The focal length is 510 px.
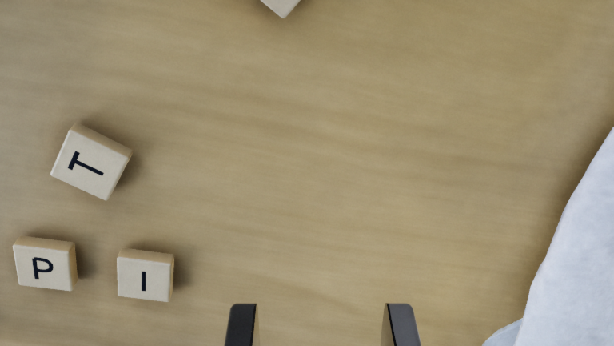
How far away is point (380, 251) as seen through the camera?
18.4cm

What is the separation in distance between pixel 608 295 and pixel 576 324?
15mm

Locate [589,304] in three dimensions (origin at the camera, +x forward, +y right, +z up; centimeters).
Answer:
(17.0, 9.5, -4.4)

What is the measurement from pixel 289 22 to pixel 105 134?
6.8 cm

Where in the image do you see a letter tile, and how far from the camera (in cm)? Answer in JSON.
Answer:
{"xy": [56, 266], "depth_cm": 17.8}

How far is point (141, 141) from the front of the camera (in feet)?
0.525

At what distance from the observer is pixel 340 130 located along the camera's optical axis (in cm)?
15.9

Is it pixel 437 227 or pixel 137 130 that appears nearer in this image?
pixel 137 130

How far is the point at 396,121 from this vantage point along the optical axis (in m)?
0.157

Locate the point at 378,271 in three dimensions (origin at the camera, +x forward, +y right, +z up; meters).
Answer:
(0.189, 0.027, -0.037)

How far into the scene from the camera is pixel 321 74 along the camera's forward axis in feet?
0.489

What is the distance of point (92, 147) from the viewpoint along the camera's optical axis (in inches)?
6.05

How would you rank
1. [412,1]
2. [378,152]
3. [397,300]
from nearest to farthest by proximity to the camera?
[412,1] → [378,152] → [397,300]

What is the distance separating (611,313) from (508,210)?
0.048 metres

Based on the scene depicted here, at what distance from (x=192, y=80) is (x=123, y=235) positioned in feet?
0.215

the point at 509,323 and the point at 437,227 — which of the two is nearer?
the point at 437,227

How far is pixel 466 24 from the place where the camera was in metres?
0.141

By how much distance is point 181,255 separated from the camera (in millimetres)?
185
